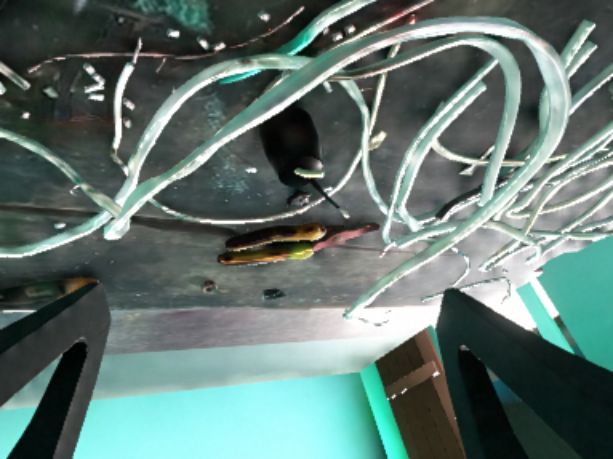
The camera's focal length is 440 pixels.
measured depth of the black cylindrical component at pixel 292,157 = 28.8 centimeters
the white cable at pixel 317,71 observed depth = 14.1 centimeters
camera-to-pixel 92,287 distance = 10.4 centimeters
